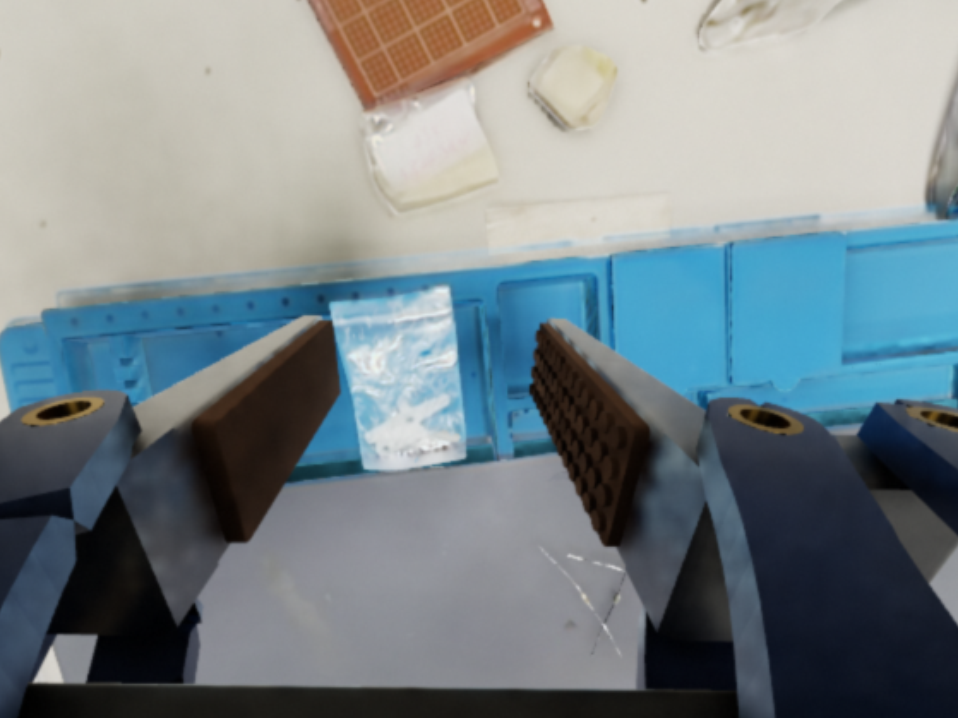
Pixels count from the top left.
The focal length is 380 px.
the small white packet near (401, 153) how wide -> about 4.1 centimetres
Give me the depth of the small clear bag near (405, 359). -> about 13.3 centimetres
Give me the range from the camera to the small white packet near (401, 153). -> about 13.2 centimetres
